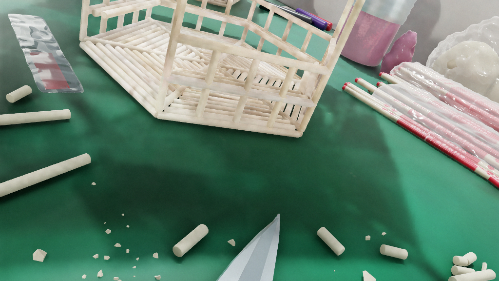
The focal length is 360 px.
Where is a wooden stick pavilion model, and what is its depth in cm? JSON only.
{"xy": [163, 56], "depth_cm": 25.6}
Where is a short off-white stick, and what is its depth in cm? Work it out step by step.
Position in the image: (197, 235)
Opposite edges: (174, 254), (207, 226)
Span in the image = sqrt((207 - 174)**2 + (254 - 226)**2) = 43 px
True span ~ 1.6 cm
Distance from the camera = focal length * true span / span in the image = 360 * 1.6 / 43 = 13.4 cm
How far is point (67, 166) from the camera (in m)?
0.143
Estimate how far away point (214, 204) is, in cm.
15.8
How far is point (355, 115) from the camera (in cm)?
30.2
